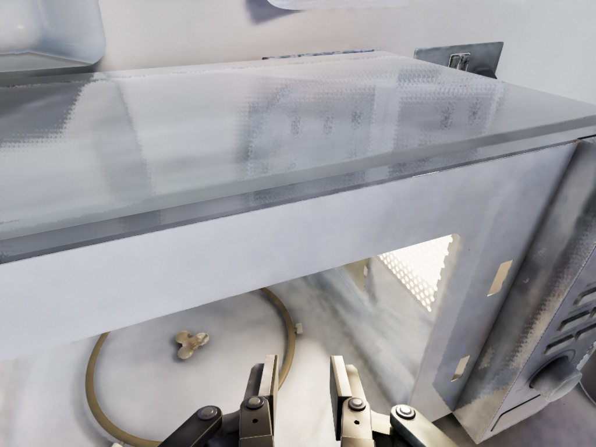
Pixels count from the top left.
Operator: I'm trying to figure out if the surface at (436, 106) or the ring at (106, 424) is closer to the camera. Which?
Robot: The surface at (436, 106)
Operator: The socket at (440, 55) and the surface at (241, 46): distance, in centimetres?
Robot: 25.7 centimetres
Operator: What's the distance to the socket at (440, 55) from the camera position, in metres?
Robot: 0.445 metres
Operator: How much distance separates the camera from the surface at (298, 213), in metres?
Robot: 0.121 metres
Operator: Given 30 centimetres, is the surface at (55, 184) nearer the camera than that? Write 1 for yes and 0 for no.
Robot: 1
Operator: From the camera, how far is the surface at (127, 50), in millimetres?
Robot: 317 millimetres
